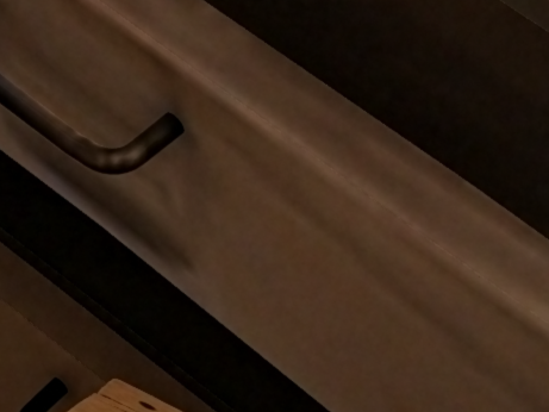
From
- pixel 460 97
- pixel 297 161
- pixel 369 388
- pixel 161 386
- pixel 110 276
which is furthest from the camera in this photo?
pixel 110 276

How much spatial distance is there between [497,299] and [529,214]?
0.154m

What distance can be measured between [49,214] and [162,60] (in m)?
0.413

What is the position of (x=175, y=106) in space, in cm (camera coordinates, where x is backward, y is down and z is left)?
(-78.6, -2.9, 2.9)

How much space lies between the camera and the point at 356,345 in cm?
80.1

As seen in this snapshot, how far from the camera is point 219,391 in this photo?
44.06 inches

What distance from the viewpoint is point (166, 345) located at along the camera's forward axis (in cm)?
113.4

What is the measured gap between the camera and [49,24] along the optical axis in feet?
2.676

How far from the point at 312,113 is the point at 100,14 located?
77mm

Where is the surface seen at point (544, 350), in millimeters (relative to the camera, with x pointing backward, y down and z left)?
(-716, 39, -72)

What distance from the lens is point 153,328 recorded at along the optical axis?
113.9 centimetres

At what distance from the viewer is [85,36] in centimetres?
80.1

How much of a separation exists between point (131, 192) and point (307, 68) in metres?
0.088

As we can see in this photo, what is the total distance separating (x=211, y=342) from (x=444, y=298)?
403mm

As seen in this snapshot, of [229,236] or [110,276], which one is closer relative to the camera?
[229,236]

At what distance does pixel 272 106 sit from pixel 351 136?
25mm

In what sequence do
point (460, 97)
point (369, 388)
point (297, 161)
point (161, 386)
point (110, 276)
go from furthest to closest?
point (110, 276) > point (161, 386) > point (460, 97) > point (369, 388) > point (297, 161)

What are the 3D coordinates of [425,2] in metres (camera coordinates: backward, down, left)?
(-0.922, -0.070, -0.052)

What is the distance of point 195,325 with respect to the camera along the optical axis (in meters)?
1.139

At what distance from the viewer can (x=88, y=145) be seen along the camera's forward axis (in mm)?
784

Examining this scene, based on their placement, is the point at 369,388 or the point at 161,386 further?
the point at 161,386

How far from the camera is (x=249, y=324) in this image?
2.801 ft

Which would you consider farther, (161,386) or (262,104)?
(161,386)
